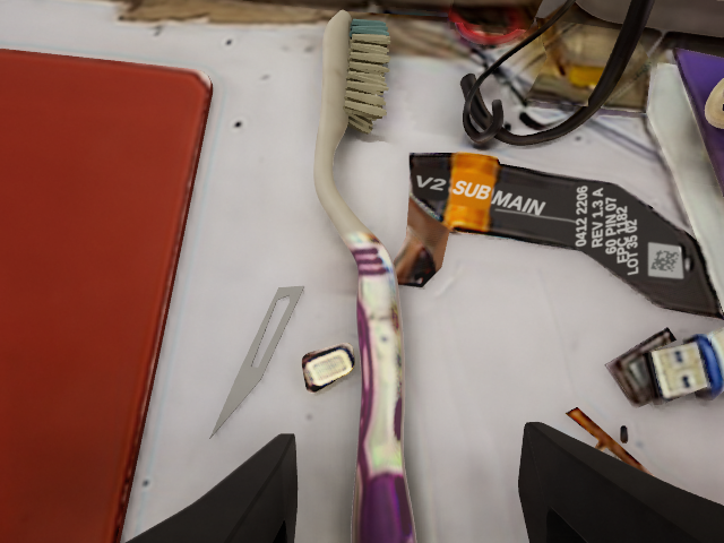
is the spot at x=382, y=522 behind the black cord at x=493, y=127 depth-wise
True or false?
false

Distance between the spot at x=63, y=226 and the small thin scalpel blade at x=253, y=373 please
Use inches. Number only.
2.5

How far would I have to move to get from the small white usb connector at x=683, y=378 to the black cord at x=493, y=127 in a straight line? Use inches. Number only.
3.0

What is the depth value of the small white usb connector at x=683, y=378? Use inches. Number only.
5.3

